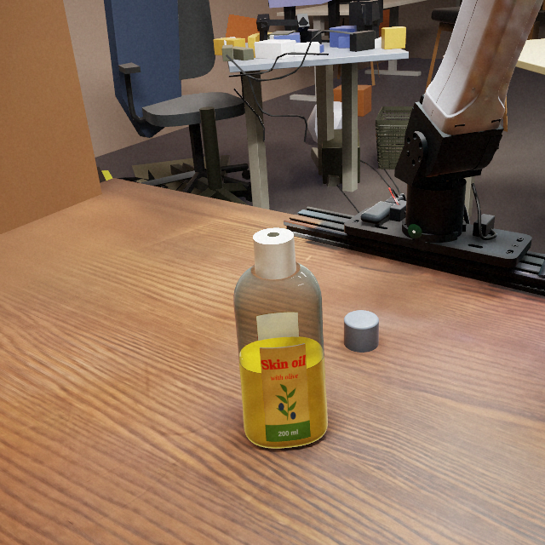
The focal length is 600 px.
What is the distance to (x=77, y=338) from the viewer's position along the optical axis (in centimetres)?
58.9

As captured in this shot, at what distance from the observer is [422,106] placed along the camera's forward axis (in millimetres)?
588

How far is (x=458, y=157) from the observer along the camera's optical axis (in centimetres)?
58.8

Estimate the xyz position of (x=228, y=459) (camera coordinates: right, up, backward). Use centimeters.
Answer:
(-3.2, -13.5, -43.1)

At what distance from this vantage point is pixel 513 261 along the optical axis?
1.980 feet

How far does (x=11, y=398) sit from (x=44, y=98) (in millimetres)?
511

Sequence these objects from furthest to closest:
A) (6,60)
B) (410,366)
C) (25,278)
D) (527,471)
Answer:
(6,60)
(25,278)
(410,366)
(527,471)

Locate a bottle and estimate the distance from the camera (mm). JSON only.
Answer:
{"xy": [266, 370], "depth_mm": 403}

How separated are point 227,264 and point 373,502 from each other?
0.385 m

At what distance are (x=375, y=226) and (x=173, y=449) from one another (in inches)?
14.55

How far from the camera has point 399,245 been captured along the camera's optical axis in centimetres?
68.8

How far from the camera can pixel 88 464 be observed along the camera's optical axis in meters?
0.435

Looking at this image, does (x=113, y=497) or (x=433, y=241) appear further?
(x=433, y=241)

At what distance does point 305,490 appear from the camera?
0.401 m

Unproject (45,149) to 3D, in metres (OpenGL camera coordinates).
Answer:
(-0.334, 0.181, -0.879)

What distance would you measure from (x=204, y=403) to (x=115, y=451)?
80 millimetres

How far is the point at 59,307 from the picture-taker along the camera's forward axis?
647 mm

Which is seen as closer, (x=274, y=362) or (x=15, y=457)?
(x=274, y=362)
